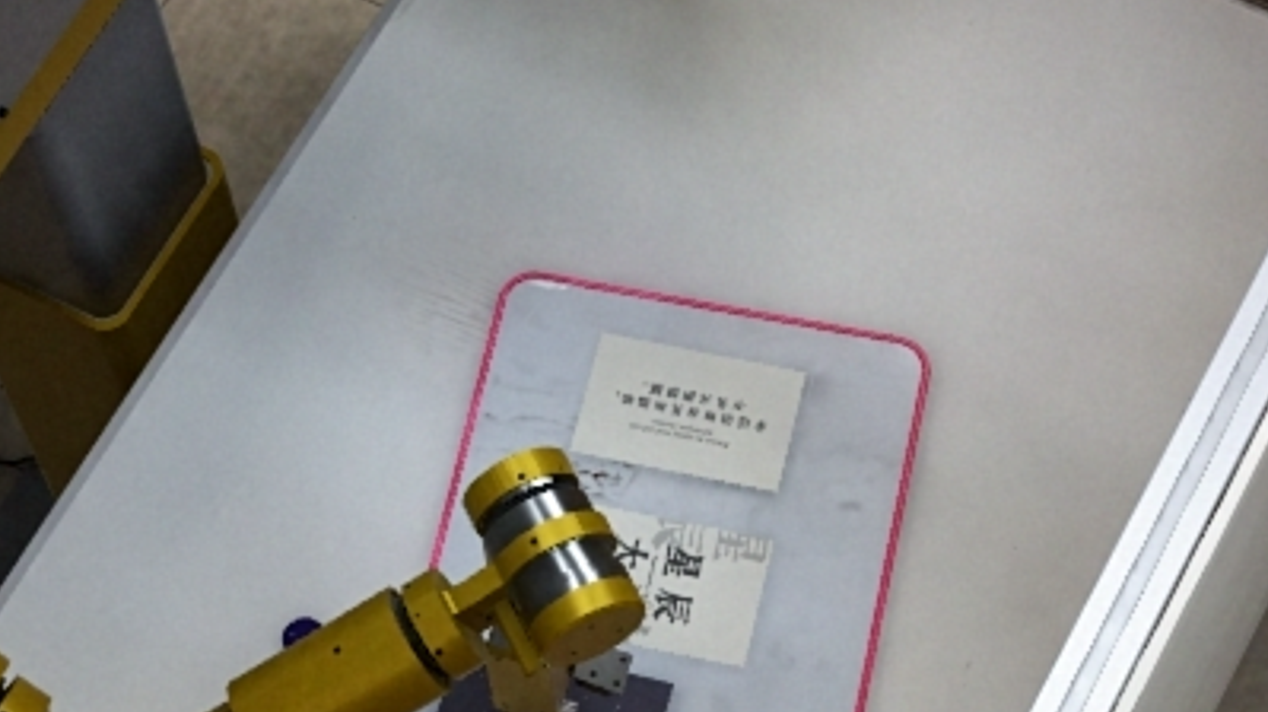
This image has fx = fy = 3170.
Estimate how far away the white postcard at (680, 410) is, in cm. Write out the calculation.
Real span ≈ 14.3 cm
Edge pixels: (585, 391), (791, 432)
Span in the image = √((791 - 585)² + (432 - 391)²) = 210 px
Depth = focal length · real span / span in the image = 3170 · 14.3 / 210 = 215.9 cm
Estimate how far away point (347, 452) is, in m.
2.156
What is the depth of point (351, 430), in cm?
216.3
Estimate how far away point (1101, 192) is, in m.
2.210
